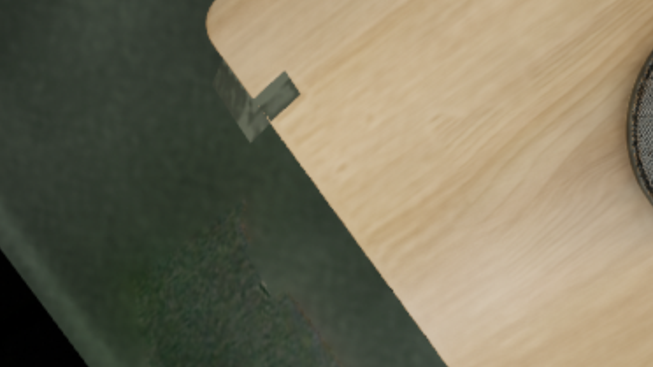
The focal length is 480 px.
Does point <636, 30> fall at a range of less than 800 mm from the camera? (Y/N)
Y.
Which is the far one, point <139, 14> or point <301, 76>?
Probably point <139, 14>.
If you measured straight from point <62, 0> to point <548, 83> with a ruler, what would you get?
Close to 1084 mm.
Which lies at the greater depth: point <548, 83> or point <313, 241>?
Point <313, 241> is the more distant one.
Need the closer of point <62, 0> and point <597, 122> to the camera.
Point <597, 122> is closer to the camera.
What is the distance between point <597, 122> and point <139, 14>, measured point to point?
973 mm or so.
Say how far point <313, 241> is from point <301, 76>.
Straight line: 705 mm.
